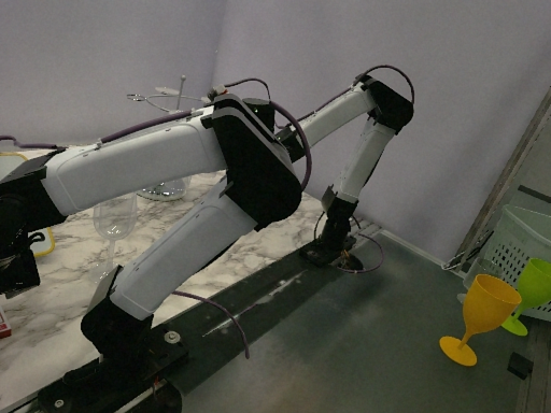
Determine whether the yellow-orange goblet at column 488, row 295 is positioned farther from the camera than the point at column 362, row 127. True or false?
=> false
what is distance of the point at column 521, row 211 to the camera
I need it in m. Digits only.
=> 1.124
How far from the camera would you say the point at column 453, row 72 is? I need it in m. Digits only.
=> 1.062
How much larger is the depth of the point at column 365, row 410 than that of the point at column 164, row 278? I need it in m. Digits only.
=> 0.172
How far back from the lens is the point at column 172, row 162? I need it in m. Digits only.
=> 0.399
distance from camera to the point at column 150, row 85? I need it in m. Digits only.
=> 1.343
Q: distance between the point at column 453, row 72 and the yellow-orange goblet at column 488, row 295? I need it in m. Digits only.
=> 0.620
